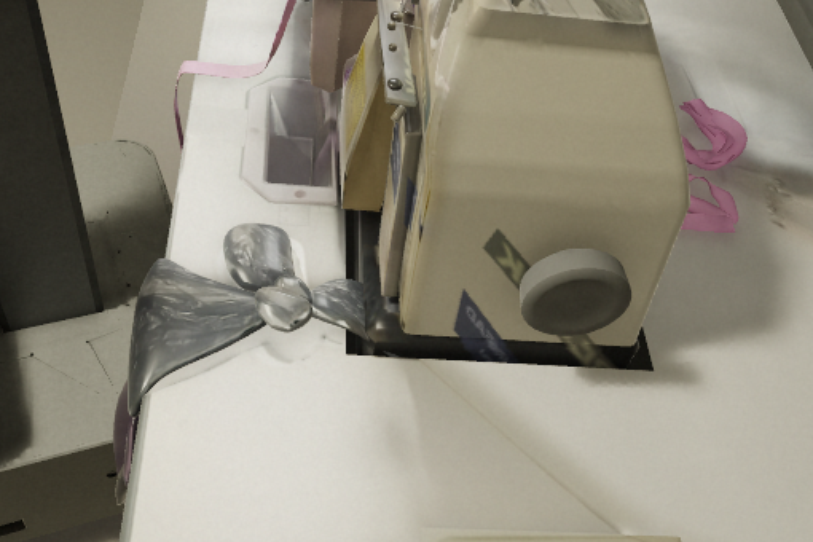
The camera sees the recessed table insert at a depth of 68.8 cm.
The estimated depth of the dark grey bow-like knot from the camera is 52.2 cm.
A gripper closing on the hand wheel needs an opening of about 6.1 cm.
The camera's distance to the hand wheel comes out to 46.7 cm.
